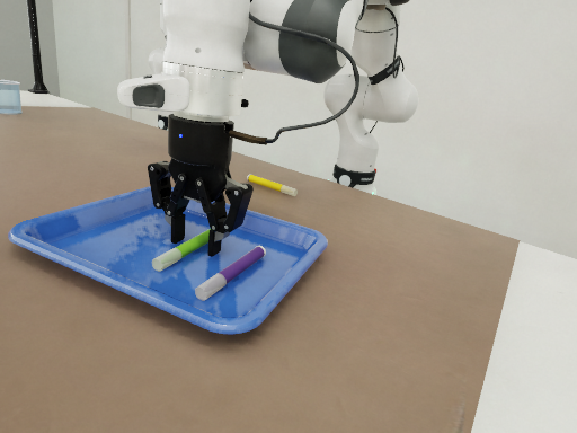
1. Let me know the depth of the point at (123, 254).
The point at (123, 254) has a depth from the camera of 43.9 cm.
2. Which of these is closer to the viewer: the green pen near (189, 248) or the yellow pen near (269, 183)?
Looking at the green pen near (189, 248) and the yellow pen near (269, 183), what sits nearer the lens is the green pen.
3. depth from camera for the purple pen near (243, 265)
From where the picture was taken, the purple pen near (243, 265) is about 43.1 cm away.
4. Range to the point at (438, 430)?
The point at (438, 430) lies at roughly 27.4 cm from the camera.
